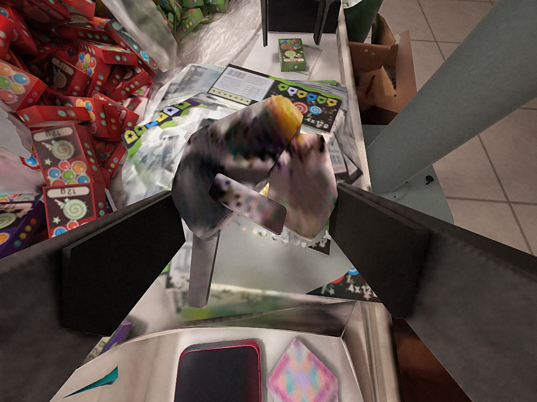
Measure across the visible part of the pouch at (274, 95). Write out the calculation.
Physical span ~ 18.9 cm
Edges: (218, 77), (336, 115)
Span in pixels = sqrt((336 - 218)**2 + (115 - 77)**2) = 124 px
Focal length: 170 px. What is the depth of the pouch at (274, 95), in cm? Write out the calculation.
Depth = focal length * physical span / span in pixels = 170 * 18.9 / 124 = 25.9 cm
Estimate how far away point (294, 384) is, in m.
0.16
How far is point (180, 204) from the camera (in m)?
0.08
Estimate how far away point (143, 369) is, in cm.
16.0
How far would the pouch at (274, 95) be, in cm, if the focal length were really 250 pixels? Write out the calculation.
Depth = focal length * physical span / span in pixels = 250 * 18.9 / 124 = 38.1 cm
